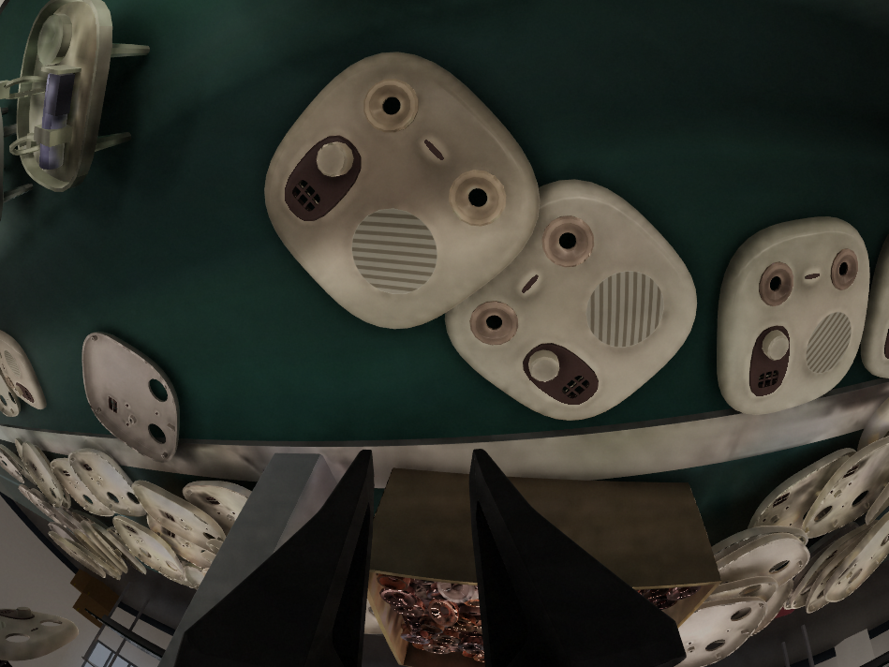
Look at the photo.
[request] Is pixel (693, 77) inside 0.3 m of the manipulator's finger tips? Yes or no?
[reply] yes
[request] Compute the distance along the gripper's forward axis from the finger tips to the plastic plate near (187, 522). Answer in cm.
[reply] Looks like 12.0 cm.
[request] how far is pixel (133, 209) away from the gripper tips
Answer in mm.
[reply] About 216 mm from pixel (133, 209).
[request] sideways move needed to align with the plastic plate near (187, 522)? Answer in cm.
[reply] Something like 22.5 cm to the left.
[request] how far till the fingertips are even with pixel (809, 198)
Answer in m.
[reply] 0.053 m along the approach axis.
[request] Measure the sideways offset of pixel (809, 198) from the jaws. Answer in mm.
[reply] For pixel (809, 198): 181 mm to the right.
